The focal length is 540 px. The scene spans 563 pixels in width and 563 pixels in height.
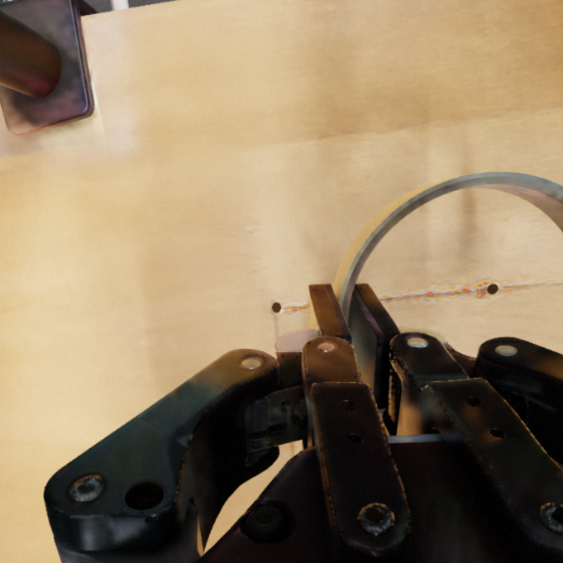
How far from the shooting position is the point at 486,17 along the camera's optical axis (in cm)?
25.0

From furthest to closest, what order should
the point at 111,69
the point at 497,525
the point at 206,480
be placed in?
the point at 111,69, the point at 206,480, the point at 497,525

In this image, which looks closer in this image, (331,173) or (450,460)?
(450,460)

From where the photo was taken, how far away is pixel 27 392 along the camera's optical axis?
27.9 centimetres

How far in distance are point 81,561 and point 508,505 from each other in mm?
65

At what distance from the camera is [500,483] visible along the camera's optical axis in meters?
0.080

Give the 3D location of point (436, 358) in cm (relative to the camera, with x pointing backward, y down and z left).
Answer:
(-12.1, 1.7, -3.4)

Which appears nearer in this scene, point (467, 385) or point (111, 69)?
point (467, 385)

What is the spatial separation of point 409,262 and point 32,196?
18.7cm

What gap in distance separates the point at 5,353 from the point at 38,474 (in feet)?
0.235

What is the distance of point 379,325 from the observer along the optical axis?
5.65 inches

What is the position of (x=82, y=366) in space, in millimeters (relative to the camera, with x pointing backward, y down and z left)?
(-276, 45, 106)

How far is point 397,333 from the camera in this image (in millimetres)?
139

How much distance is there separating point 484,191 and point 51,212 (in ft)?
0.678

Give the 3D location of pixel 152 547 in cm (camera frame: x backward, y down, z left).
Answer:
(-8.0, 4.2, 2.0)

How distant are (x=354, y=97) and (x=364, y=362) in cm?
14.8

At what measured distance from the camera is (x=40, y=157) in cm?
26.2

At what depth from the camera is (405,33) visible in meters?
0.251

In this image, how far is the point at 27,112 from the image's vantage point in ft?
0.817

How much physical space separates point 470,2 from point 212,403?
8.76 inches

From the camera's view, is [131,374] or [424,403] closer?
[424,403]

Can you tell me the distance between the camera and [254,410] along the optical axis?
0.385ft

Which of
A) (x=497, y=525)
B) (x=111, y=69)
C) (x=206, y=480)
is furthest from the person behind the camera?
(x=111, y=69)
